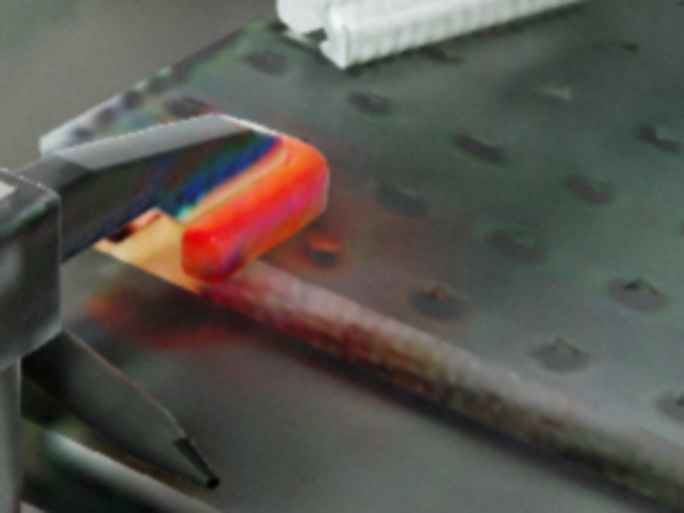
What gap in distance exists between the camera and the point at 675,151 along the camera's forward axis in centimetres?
59.4

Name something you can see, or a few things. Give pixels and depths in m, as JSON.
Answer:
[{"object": "pen", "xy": [108, 394], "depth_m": 0.522}]

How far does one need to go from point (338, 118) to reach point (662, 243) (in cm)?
7.3

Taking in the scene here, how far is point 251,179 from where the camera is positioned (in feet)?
1.847

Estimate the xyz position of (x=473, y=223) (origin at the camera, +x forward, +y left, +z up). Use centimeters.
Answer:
(56.8, -2.4, 0.6)

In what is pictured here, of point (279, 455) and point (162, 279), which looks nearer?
point (279, 455)

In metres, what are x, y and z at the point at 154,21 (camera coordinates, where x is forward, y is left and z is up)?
(0.662, 0.040, 0.050)

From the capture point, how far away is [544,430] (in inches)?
20.78

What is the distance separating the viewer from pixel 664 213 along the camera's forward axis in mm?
574

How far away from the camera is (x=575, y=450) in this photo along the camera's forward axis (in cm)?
52.5

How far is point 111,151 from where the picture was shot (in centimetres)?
53.3

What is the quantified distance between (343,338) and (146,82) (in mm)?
86

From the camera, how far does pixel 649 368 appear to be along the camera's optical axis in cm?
53.0

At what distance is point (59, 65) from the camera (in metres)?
0.644

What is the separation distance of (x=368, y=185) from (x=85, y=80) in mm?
86

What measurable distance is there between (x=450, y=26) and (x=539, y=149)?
44mm
